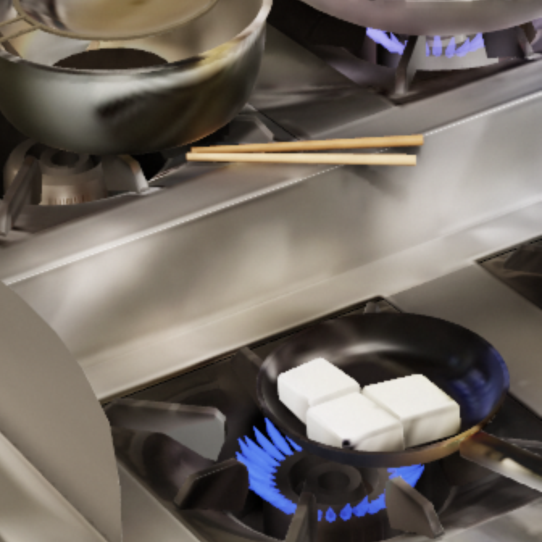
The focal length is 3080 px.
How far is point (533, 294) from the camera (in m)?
2.589
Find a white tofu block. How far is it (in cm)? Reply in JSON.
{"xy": [436, 408], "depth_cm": 236.5}
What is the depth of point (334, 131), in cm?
266.6
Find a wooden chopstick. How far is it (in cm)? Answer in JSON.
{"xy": [268, 157], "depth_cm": 262.2}
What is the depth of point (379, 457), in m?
2.330
